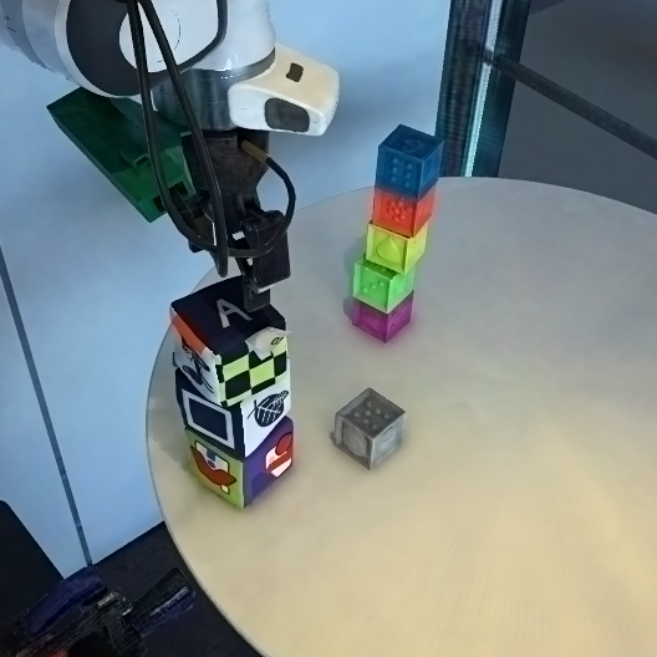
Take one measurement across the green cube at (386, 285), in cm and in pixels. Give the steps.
Actual size ≈ 7.6 cm
Opposite edges: (353, 279), (411, 290)
Size in pixels = √((411 − 353)² + (290 − 279)²) = 59 px
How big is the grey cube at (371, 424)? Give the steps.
Actual size ≈ 7.6 cm
Opposite edges: (349, 455), (389, 400)
Size in pixels = √((389 − 349)² + (455 − 400)²) = 68 px
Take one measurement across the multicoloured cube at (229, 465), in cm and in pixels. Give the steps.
Actual size ≈ 10.5 cm
Opposite edges: (190, 470), (292, 459)
Size in pixels = √((292 − 190)² + (470 − 459)²) = 103 px
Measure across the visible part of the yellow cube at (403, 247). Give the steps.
Actual size ≈ 7.4 cm
Opposite edges: (365, 247), (424, 247)
Size in pixels = 424 − 365 = 59 px
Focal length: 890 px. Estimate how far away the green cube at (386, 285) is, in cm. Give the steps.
Depth = focal length × actual size / size in pixels = 890 × 7.6 / 59 = 114.6 cm
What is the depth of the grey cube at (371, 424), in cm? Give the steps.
Depth = focal length × actual size / size in pixels = 890 × 7.6 / 68 = 99.5 cm
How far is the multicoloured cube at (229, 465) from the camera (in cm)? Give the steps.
Depth = focal length × actual size / size in pixels = 890 × 10.5 / 103 = 90.7 cm
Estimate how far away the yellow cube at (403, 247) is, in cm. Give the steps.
Depth = focal length × actual size / size in pixels = 890 × 7.4 / 59 = 111.6 cm
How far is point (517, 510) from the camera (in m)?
0.961
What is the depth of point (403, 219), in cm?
100.7
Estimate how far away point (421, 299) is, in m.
1.189
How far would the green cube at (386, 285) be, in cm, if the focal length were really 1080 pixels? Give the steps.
Depth = focal length × actual size / size in pixels = 1080 × 7.6 / 59 = 139.1 cm
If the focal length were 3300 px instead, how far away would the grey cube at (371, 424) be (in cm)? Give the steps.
Depth = focal length × actual size / size in pixels = 3300 × 7.6 / 68 = 368.8 cm
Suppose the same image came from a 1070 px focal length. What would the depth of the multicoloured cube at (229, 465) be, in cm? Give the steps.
Depth = focal length × actual size / size in pixels = 1070 × 10.5 / 103 = 109.1 cm
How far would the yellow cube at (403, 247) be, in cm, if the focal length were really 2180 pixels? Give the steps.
Depth = focal length × actual size / size in pixels = 2180 × 7.4 / 59 = 273.4 cm
